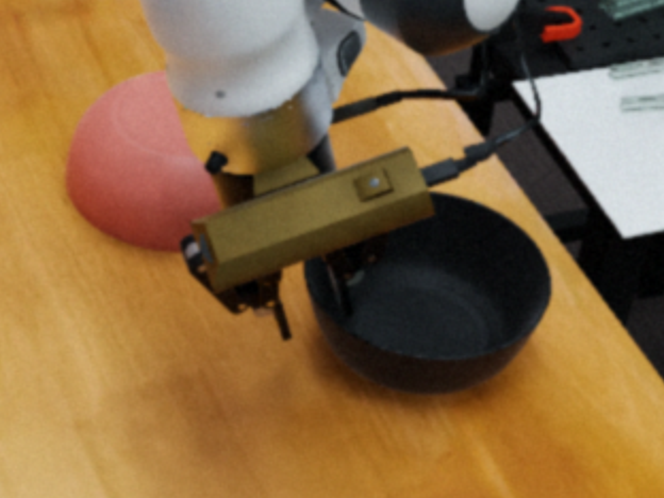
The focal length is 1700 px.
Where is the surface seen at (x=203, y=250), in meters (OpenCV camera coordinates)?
(-0.071, 0.001, 0.954)

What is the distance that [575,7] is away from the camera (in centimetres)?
148.5

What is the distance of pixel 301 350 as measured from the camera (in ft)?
3.842

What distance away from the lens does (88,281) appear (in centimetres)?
120.5

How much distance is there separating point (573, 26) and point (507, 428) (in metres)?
0.443

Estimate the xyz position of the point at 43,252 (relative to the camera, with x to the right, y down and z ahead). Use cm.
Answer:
(-20.4, 0.2, 122.4)

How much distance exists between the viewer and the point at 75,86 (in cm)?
137.2

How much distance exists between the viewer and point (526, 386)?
1.162m

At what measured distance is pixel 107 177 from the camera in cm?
122.4

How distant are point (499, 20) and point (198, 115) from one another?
17.6cm

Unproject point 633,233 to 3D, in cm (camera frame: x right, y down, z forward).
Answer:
(22.8, -1.2, 127.7)

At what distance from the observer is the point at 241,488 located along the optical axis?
1.075m

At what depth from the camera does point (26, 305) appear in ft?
3.881

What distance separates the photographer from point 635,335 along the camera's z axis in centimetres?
228.5
